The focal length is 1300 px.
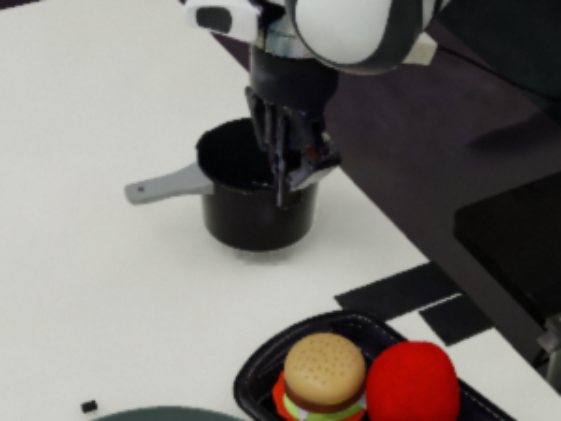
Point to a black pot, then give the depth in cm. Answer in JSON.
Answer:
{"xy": [230, 156], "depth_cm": 125.0}

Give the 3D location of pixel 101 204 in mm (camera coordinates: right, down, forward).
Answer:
(-172, -6, 1275)

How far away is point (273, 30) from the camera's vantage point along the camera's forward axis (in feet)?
3.290

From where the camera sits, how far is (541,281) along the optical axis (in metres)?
1.177

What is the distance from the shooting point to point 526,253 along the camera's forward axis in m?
1.207

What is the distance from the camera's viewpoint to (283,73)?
1.035 m

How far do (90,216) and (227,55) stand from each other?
0.314 m

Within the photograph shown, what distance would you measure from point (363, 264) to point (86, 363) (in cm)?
27.3

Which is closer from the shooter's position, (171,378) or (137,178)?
(171,378)

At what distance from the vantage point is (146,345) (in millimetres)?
1131

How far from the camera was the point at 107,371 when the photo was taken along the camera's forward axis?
1.106 metres

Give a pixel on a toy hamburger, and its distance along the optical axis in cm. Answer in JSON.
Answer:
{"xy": [331, 386], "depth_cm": 101.7}

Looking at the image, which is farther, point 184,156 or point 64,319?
point 184,156

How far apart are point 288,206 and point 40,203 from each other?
265 millimetres

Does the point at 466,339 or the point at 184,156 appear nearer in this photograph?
the point at 466,339

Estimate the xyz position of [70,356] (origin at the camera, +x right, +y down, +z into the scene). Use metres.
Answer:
(-0.177, 0.123, 1.119)

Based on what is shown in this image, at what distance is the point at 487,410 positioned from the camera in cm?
103.7

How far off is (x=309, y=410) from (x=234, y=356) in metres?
0.115

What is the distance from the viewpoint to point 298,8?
0.877 metres
